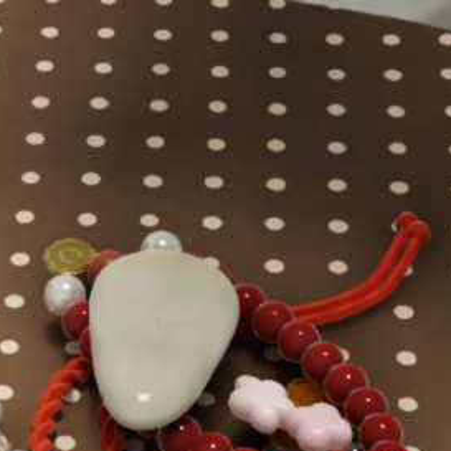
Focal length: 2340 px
Is the pale green pendant more than 50 millimetres wide, edge to edge?
no
Give me the range from the camera to the red bead bracelet at 342,390. Answer in mm. Number only.
411
What's the distance to the pale green pendant from the camera position? Answer in mm. Number only.
408
